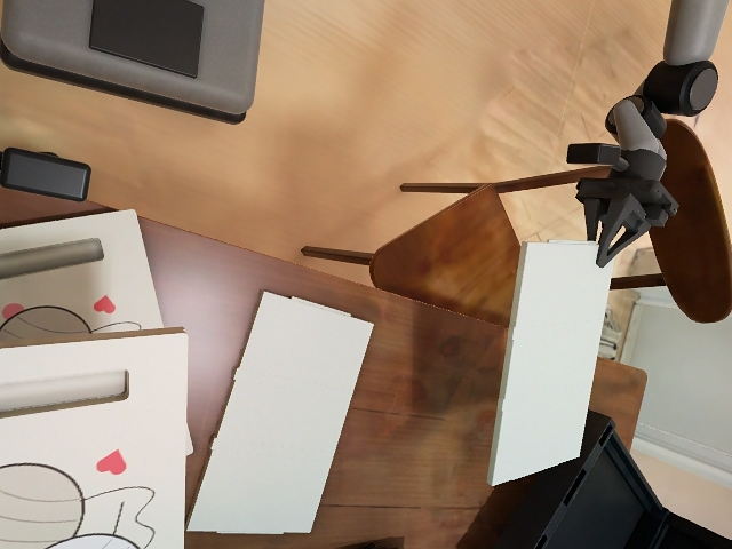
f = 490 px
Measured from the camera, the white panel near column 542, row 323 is 563 millimeters away.
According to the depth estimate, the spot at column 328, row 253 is 1268 millimeters from the camera.
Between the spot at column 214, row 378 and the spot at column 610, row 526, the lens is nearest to the spot at column 214, row 378.
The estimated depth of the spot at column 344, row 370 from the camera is 651 millimeters.
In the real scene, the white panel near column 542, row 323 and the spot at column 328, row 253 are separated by 773 millimeters, point to point.
